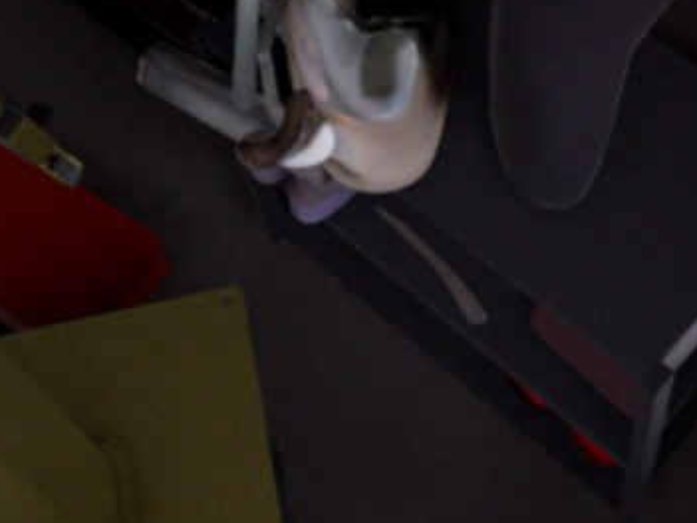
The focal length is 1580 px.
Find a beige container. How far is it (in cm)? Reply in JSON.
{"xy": [388, 64], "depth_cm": 146.1}
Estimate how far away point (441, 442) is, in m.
2.08
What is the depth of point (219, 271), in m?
2.22
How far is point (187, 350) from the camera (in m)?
1.87
